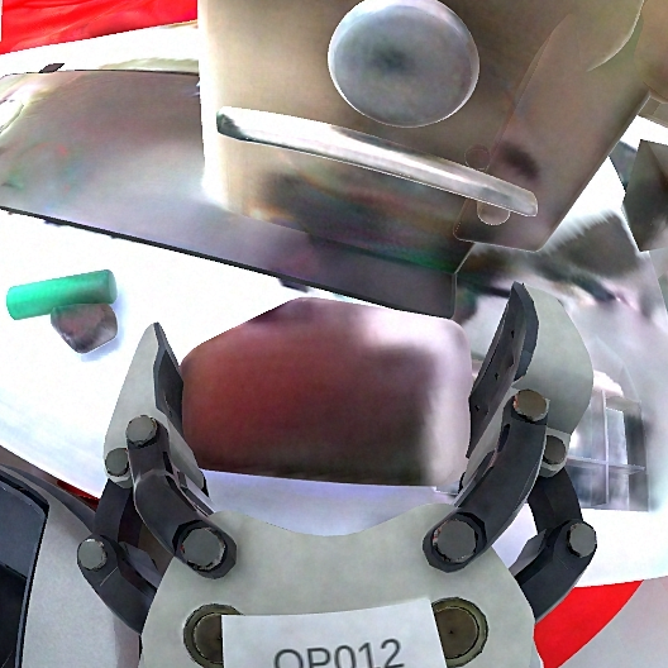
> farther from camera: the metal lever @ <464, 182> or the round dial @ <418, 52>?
the metal lever
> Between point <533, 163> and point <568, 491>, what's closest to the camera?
point <568, 491>
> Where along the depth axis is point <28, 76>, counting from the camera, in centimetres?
25.1 cm
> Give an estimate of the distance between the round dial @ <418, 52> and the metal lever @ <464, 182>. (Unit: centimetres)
4.7 cm
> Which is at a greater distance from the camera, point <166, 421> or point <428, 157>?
point <428, 157>
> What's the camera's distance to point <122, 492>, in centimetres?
8.1 cm
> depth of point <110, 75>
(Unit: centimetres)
25.3 cm
